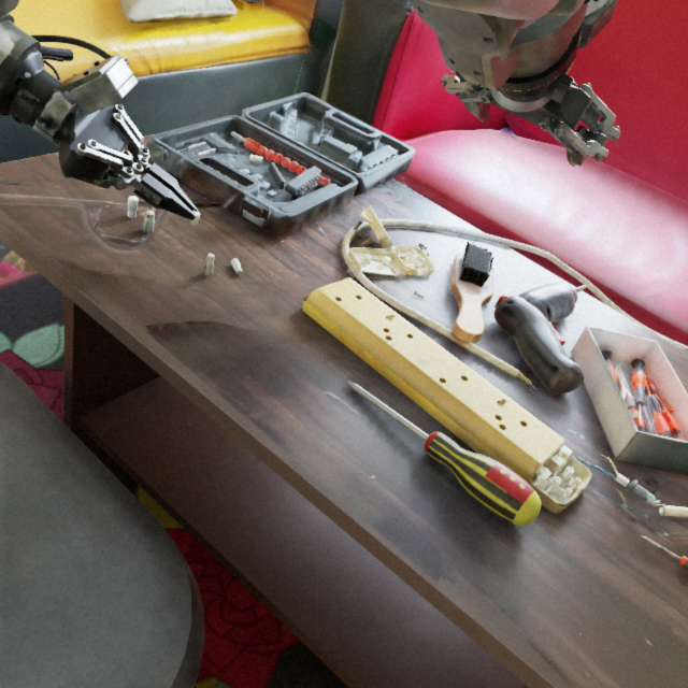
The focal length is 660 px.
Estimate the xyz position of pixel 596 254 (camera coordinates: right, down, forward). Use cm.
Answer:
(40.1, -14.3, 105.7)

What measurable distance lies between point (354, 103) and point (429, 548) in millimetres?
910

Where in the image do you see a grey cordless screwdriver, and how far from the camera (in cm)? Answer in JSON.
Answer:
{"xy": [518, 315], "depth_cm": 70.1}

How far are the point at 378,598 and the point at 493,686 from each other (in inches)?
6.24

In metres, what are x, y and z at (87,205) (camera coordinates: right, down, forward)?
(-0.270, -0.146, 0.701)

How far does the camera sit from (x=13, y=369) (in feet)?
3.631

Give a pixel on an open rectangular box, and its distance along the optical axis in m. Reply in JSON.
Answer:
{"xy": [607, 404], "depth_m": 0.645}

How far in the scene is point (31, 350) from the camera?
1.148 m

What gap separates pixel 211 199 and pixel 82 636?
1.553 feet

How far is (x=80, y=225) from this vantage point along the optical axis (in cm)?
67.1

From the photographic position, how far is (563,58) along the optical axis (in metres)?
0.412

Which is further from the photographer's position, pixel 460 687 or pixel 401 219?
pixel 401 219

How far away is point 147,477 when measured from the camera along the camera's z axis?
2.751ft

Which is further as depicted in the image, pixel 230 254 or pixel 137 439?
pixel 137 439

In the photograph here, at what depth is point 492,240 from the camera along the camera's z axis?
0.886 metres

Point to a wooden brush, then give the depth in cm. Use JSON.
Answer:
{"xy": [467, 267], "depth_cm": 75.1}

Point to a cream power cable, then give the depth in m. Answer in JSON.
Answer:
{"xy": [493, 358], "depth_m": 0.672}

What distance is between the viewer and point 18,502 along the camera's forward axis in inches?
25.06

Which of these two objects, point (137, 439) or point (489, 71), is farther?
point (137, 439)

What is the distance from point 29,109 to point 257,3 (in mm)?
1285

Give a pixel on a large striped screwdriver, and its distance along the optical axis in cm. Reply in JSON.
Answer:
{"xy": [507, 488], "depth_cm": 50.4}

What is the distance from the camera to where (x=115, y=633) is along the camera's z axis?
1.886 feet
